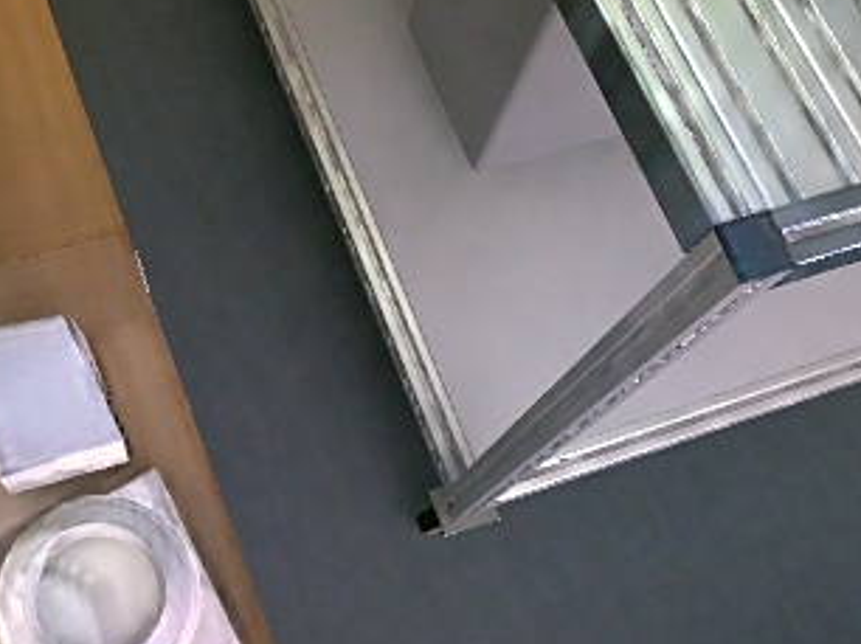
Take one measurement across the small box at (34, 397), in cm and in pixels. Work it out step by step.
Actual size ≈ 9.6 cm
Endpoints: (3, 326), (69, 477)
Size in the image = √((69 - 3)² + (477 - 326)²) = 165 px
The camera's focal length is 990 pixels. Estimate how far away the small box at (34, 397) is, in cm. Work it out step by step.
Depth = focal length × actual size / size in the image = 990 × 9.6 / 165 = 57.6 cm
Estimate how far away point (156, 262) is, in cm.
147.6
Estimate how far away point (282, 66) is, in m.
1.438
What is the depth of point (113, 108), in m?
1.559
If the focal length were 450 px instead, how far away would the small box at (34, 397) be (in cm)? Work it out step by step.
Depth = focal length × actual size / size in the image = 450 × 9.6 / 165 = 26.2 cm
